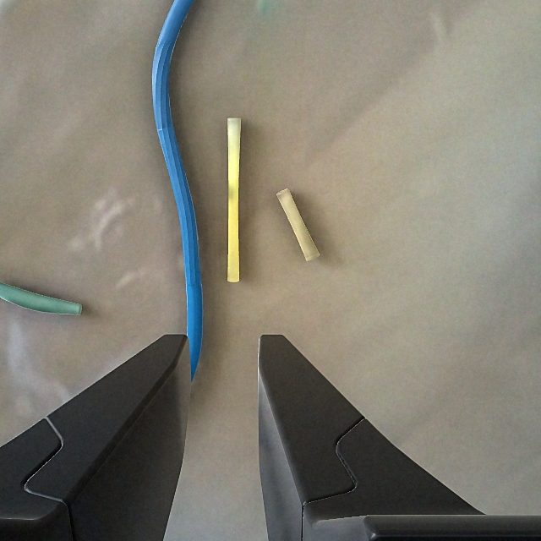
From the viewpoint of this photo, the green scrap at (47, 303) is 6 in away.
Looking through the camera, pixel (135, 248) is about 6 in away.
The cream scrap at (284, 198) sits 6 in from the camera.
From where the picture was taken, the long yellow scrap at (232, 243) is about 6 in away.
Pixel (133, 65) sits 6 in from the camera.
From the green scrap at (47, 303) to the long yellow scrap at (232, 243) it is 2 in.
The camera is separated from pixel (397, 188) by 6 in.
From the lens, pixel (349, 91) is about 6 in away.
